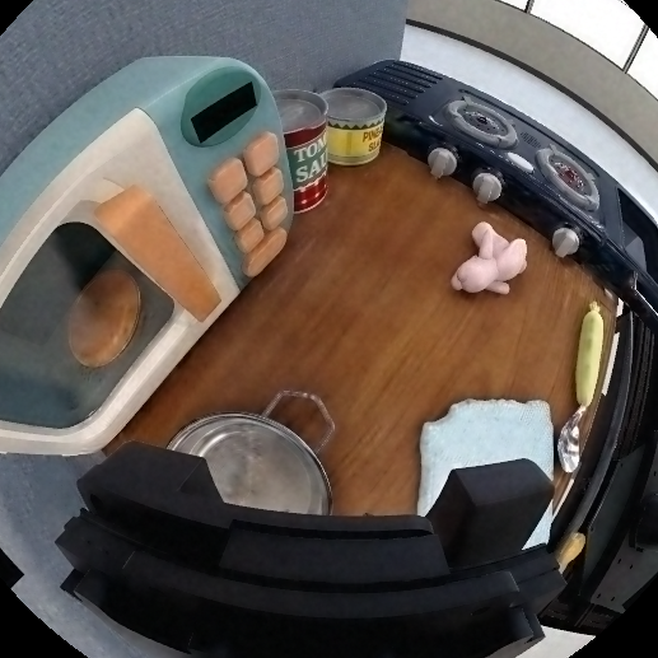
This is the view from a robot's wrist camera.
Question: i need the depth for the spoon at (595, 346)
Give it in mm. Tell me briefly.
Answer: About 171 mm from the camera.

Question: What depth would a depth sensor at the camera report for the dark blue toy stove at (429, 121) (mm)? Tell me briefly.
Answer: Maybe 217 mm.

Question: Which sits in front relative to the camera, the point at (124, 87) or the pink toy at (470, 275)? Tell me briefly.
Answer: The point at (124, 87), by the look of it.

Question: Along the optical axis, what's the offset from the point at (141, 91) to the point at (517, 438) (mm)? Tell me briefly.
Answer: by 93 mm

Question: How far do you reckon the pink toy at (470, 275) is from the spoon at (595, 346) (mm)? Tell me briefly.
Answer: About 132 mm.

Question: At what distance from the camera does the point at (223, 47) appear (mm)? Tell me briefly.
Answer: About 144 mm.

